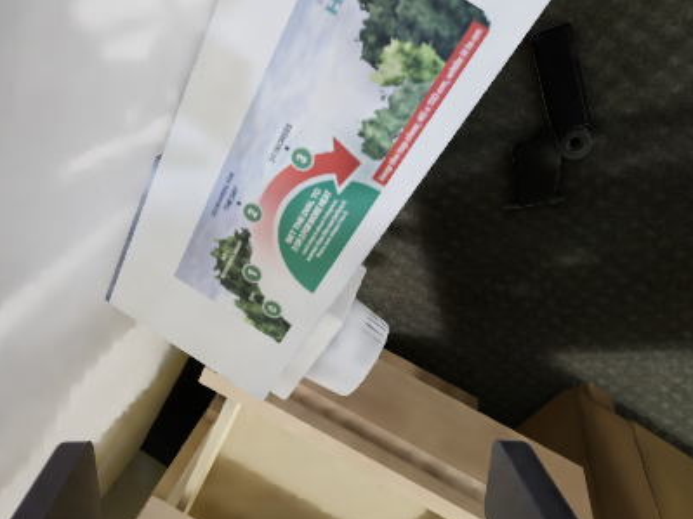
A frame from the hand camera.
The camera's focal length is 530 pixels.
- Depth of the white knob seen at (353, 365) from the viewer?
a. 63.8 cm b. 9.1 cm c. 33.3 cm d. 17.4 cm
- c
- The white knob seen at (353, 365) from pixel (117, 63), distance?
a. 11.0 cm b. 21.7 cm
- b
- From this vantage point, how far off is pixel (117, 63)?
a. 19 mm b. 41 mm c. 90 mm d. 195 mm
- d
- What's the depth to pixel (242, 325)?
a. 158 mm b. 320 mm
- b
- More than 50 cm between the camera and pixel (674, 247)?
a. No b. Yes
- b
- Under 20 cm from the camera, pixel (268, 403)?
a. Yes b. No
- b
